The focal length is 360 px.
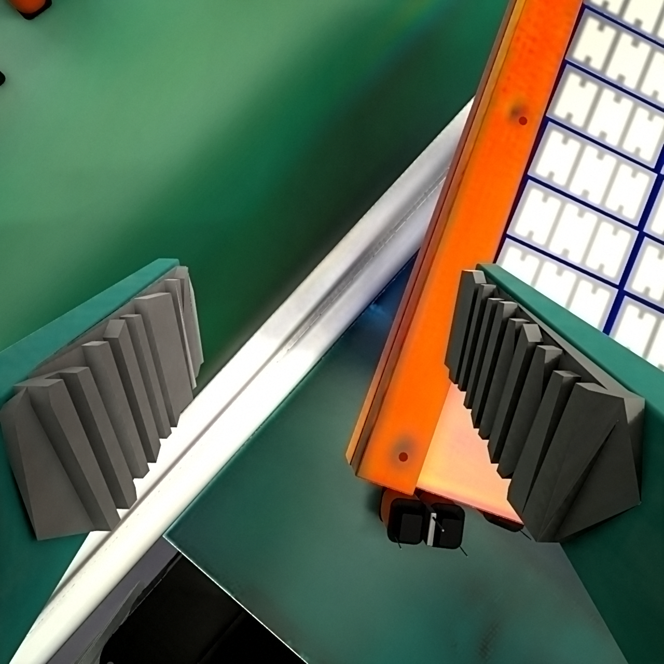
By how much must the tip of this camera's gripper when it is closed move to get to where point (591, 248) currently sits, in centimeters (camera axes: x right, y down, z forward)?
(8.8, -2.5, 4.2)

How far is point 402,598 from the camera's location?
0.274 m

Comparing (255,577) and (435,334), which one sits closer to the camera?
(435,334)

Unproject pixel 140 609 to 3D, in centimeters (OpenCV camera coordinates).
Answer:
(-34.3, 49.8, 64.2)

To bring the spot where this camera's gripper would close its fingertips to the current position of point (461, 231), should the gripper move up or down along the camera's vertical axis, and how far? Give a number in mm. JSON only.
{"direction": "up", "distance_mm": 29}

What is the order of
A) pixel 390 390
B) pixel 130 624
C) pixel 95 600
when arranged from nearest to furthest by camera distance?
pixel 390 390 → pixel 95 600 → pixel 130 624

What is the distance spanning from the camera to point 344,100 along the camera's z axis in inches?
11.39

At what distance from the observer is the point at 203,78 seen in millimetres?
282

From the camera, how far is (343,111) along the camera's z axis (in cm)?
28.9

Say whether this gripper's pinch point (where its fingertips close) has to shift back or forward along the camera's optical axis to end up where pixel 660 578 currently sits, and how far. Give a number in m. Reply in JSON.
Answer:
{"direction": "back", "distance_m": 0.046}

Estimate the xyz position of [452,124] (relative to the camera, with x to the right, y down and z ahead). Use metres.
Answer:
(0.097, -0.167, 0.288)

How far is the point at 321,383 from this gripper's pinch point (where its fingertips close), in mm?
203

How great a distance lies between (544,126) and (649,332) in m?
0.078

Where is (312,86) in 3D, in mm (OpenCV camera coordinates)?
(-16, -198, 288)

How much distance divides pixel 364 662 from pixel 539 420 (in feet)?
1.075

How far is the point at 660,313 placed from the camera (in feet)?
0.398

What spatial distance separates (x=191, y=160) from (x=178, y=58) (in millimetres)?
82

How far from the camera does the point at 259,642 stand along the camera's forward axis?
565 mm

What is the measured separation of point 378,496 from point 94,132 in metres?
0.355

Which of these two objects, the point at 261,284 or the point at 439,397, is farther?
the point at 261,284

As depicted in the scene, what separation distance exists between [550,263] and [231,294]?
8.57 inches

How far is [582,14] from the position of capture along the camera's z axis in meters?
0.125

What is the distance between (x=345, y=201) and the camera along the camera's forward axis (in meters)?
0.286

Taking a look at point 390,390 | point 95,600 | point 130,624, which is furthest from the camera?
point 130,624

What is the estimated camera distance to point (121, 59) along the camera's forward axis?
27.8 cm

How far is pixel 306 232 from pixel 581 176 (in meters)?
0.194

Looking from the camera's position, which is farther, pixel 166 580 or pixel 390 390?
pixel 166 580
